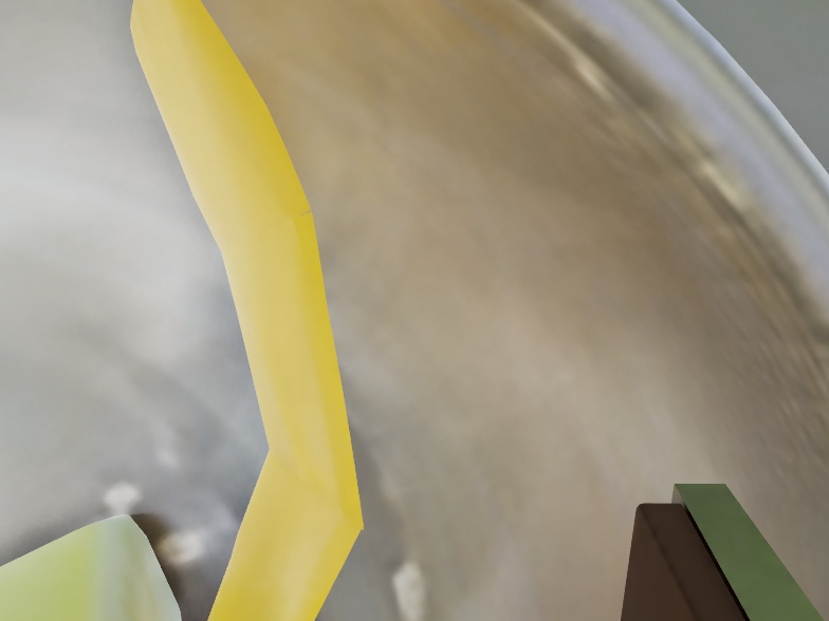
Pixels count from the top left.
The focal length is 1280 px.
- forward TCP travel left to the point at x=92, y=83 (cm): 13.4
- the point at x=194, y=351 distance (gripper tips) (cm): 14.4
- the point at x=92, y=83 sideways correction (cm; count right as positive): -2.4
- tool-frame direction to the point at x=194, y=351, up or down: down
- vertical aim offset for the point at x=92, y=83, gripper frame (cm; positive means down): -0.5
